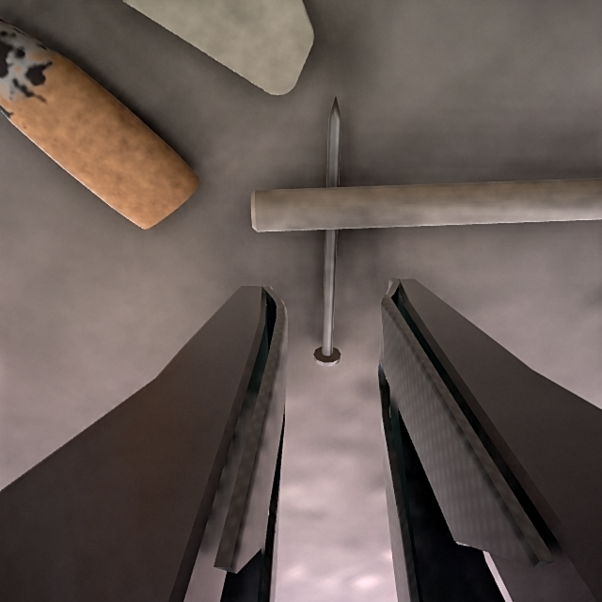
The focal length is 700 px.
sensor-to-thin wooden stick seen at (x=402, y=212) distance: 8.5 centimeters.
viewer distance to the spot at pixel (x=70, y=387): 11.2 centimeters.
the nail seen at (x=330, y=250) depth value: 9.4 centimeters.
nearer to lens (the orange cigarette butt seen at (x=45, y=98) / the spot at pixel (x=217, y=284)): The orange cigarette butt seen at (x=45, y=98).
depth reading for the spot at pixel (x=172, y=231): 9.5 centimeters.
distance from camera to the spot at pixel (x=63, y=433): 11.9 centimeters.
